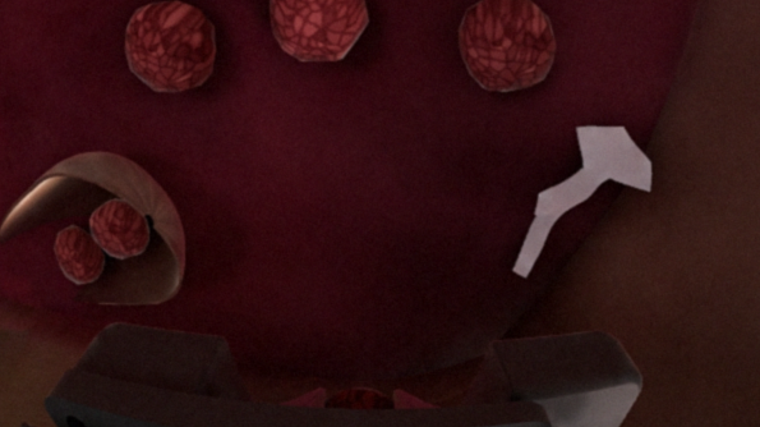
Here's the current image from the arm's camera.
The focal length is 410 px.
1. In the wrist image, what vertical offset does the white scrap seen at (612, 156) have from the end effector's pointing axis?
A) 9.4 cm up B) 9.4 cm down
A
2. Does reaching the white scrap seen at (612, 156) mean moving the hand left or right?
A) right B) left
A
